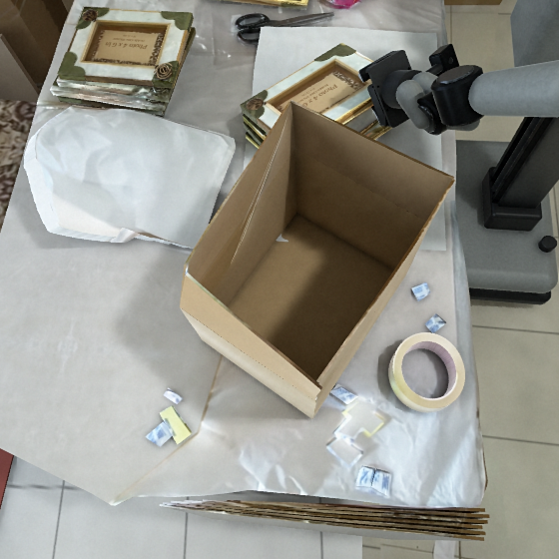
* **grip width for the packing tape roll at (457, 365):** 113 mm
* **proximity winner the plastic sheet at (214, 22) vs the flattened cardboard at (358, 514):** the flattened cardboard
* **the open brown cardboard box size along longest axis:** 358 mm
* **width across the open brown cardboard box:** 246 mm
